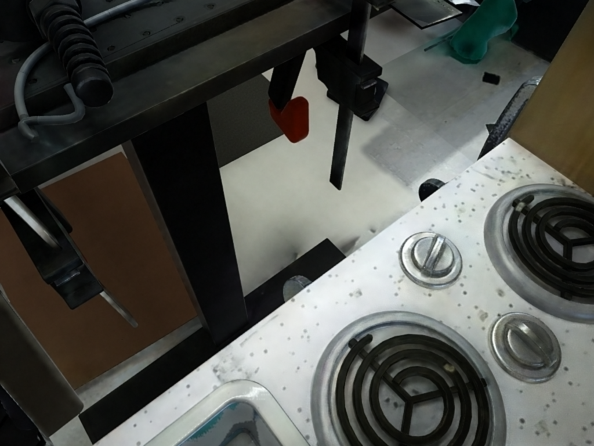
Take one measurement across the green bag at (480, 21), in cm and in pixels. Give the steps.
Real span ≈ 10.2 cm
Opposite edges: (472, 14), (496, 35)
Span in the image = sqrt((496 - 472)^2 + (35 - 14)^2) = 32 px
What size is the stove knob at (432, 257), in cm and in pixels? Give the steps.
Real span ≈ 3.5 cm
Opposite edges: (423, 237), (441, 274)
Span in the image = sqrt((441 - 423)^2 + (274 - 237)^2) = 41 px
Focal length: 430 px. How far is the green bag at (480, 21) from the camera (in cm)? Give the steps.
Depth = focal length * real span / span in the image = 430 * 10.2 / 32 = 137.1 cm
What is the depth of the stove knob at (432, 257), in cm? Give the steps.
Depth = focal length * real span / span in the image = 430 * 3.5 / 41 = 36.7 cm
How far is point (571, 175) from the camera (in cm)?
42.3
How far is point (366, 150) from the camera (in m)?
1.194
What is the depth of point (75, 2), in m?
0.253
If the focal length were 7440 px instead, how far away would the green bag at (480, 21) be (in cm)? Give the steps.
Depth = focal length * real span / span in the image = 7440 * 10.2 / 32 = 2371.5 cm
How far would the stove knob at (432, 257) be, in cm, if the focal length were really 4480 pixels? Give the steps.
Depth = focal length * real span / span in the image = 4480 * 3.5 / 41 = 382.4 cm
